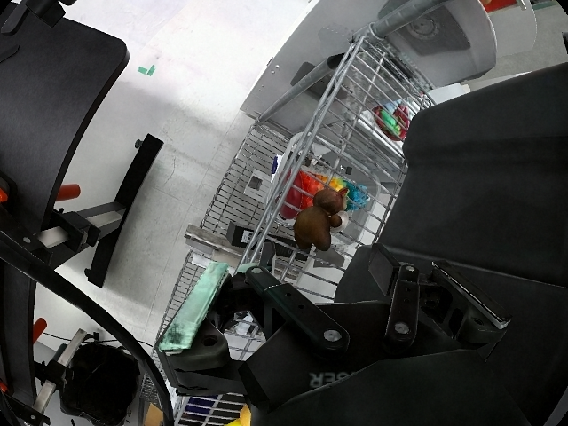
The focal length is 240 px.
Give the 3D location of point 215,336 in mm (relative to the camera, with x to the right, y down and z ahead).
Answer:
(-23, 42, 71)

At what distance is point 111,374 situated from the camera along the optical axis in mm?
656

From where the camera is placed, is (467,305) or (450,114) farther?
(450,114)

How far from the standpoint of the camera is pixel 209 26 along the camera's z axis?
801 mm

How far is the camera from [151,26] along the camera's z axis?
0.70 m

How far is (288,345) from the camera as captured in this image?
0.07 meters

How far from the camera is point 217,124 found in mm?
889

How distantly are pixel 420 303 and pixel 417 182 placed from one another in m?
0.20

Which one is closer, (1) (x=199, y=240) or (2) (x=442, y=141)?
(2) (x=442, y=141)

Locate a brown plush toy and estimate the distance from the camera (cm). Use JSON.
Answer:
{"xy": [318, 227], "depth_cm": 21.2}

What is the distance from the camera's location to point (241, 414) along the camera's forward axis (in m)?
0.23

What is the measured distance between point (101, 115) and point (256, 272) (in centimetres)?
101.7

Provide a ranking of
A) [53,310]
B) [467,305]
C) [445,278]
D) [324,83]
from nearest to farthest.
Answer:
[467,305], [445,278], [324,83], [53,310]

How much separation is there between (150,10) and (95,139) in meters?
0.65

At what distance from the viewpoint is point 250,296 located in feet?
0.37

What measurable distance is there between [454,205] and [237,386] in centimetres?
24.7

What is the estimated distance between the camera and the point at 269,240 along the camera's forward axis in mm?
745

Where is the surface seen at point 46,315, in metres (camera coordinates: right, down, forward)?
(-1.139, 0.492, 0.656)
